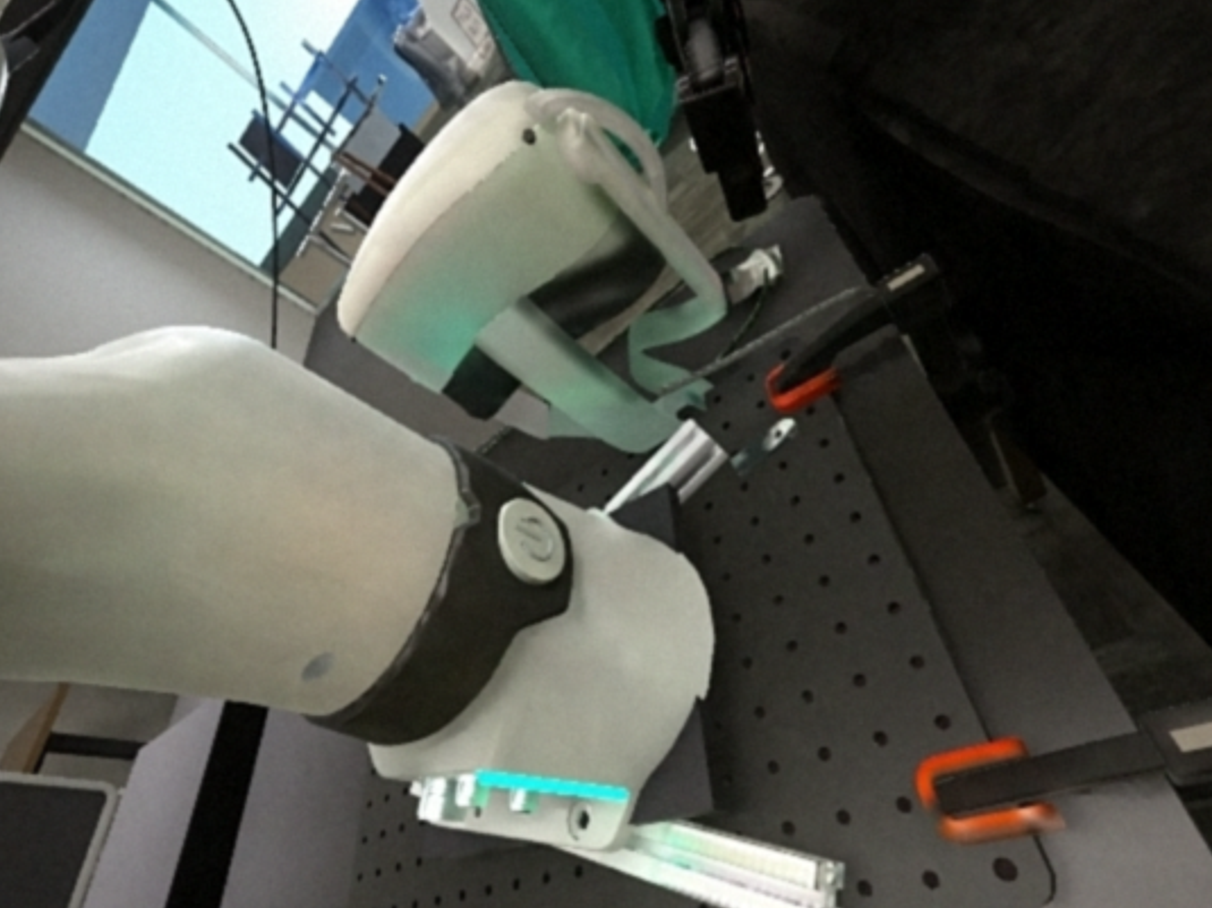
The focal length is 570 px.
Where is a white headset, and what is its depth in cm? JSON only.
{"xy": [463, 236], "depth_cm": 26.6}
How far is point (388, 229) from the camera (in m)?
0.268
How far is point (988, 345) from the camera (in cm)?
38.0
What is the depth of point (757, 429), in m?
0.350
